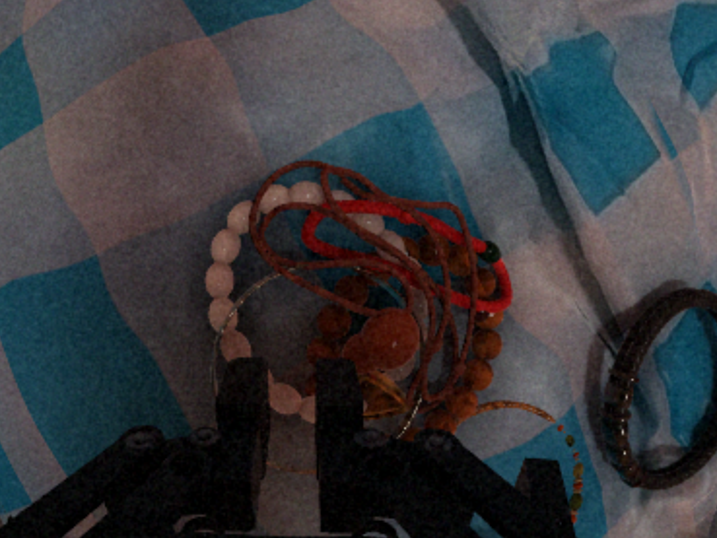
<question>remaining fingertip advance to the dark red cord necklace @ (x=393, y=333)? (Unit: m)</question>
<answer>I'd say 0.014 m.</answer>
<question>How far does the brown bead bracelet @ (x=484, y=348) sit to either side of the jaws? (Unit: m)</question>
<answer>It comes to 0.059 m to the right.</answer>
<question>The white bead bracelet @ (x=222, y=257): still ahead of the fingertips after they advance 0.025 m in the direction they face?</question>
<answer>yes</answer>
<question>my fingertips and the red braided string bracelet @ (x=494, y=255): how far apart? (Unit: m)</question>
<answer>About 0.078 m.</answer>
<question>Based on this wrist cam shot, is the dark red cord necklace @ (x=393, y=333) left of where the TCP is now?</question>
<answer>no</answer>
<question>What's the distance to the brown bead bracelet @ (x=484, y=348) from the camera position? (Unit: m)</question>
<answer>0.125 m.</answer>
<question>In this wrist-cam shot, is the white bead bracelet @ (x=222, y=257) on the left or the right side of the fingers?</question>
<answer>Hmm, left.</answer>
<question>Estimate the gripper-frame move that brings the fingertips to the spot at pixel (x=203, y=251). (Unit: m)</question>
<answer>The gripper should go 0.029 m to the left, 0.021 m up and 0.047 m forward.</answer>
